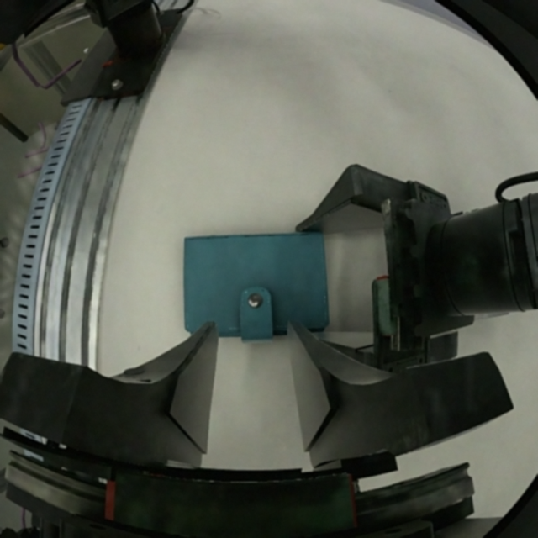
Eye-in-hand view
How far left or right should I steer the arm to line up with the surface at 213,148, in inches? About 1.4 in left.
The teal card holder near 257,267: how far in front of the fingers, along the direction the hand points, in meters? Estimated 0.058 m.
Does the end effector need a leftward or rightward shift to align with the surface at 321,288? For the surface at 321,288, it's right.
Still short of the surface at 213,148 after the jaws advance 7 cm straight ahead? Yes.
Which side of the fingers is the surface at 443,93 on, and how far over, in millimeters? Estimate: 254 mm right.
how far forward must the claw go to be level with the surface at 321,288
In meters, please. 0.044 m from the fingertips.
